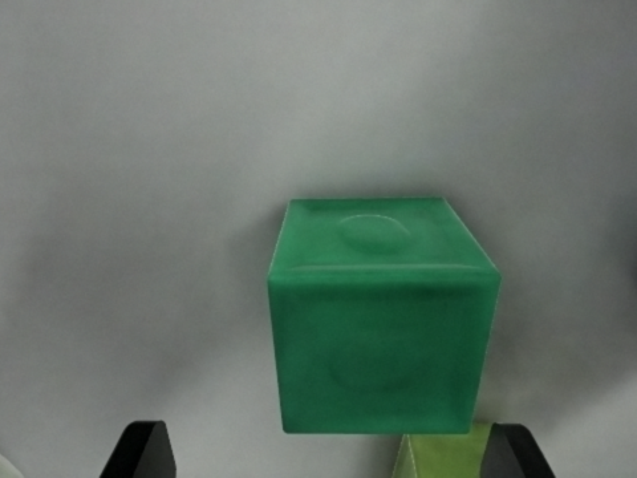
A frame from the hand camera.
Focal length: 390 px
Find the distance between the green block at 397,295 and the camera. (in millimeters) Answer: roughly 91 millimeters
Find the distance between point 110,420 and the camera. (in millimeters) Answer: roughly 193 millimeters
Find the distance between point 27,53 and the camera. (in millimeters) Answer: roughly 119 millimeters
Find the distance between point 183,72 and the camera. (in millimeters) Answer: roughly 120 millimeters
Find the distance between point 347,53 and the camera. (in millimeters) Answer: roughly 117 millimeters
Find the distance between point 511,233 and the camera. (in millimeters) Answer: roughly 142 millimeters
